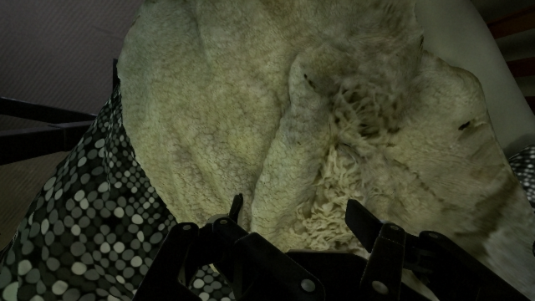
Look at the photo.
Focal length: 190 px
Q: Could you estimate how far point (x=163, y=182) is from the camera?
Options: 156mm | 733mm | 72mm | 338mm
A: 338mm
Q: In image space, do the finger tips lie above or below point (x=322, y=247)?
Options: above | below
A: above
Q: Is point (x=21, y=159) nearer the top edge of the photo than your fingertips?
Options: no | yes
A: yes
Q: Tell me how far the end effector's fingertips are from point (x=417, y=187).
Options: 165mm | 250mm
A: 250mm
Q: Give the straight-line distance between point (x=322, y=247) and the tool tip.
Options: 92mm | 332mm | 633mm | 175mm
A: 175mm
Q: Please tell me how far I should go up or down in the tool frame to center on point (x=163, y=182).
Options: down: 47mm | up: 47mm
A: down: 47mm
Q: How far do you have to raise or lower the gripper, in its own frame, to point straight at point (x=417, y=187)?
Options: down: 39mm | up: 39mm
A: down: 39mm
